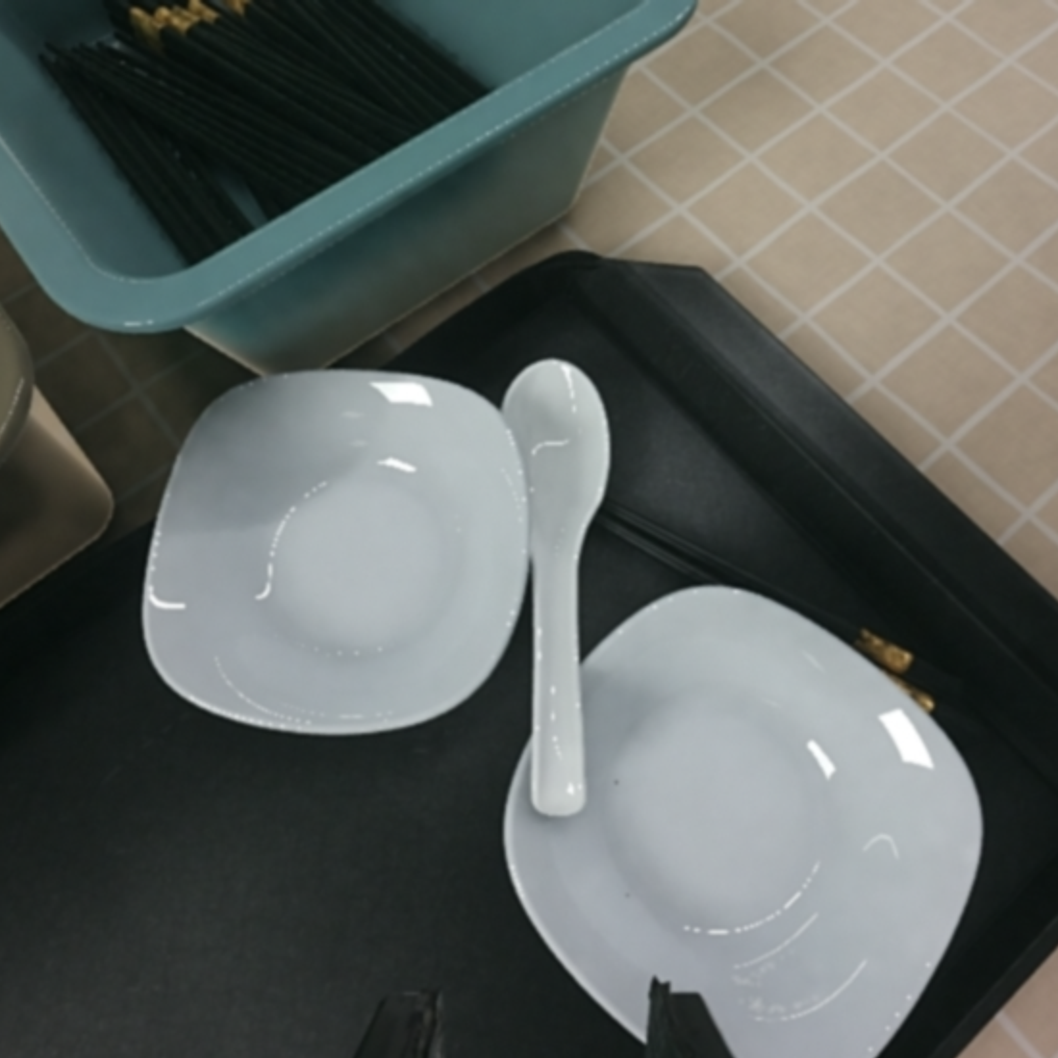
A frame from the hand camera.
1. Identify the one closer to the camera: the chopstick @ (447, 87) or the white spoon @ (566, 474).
the white spoon
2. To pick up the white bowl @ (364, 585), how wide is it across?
12.6 cm
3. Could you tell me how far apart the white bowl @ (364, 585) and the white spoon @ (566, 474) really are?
8.6 cm
